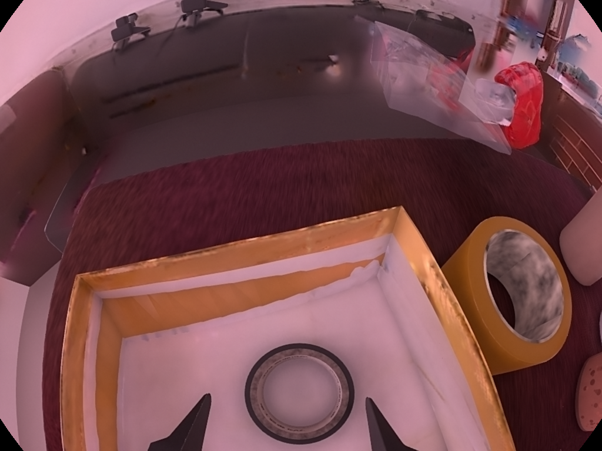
the point at 89,310 L/R of the fingertips	left
sideways move to the yellow packing tape roll at 539,336	0.160 metres to the right
left or right from the gripper to the point at 308,250	right
TCP vertical move in camera frame for the point at 308,250	up
sideways and up-down end effector shift to the point at 84,316	0.143 metres to the left; 0.003 metres up
